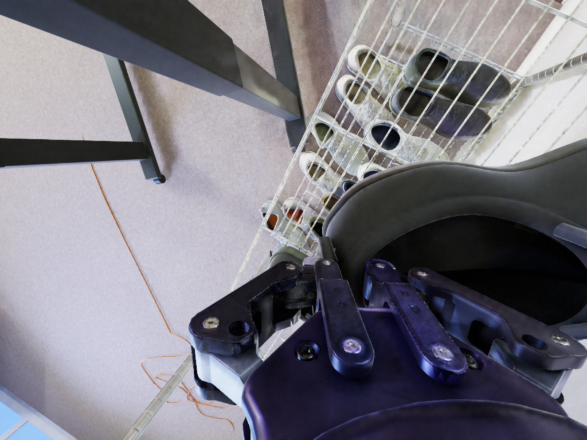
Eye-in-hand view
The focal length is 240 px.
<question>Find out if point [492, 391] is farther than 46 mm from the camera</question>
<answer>Yes.</answer>
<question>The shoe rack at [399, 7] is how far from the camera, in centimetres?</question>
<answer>It's about 59.3 cm away.</answer>
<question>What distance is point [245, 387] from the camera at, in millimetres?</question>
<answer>The camera is 64 mm from point [245, 387].</answer>
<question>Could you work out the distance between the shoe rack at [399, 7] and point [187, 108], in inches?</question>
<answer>Just about 35.4 in.</answer>
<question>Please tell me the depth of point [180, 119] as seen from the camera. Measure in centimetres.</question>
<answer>111.8 cm, roughly.</answer>
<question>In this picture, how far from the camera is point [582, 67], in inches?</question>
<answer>The depth is 20.1 in.</answer>
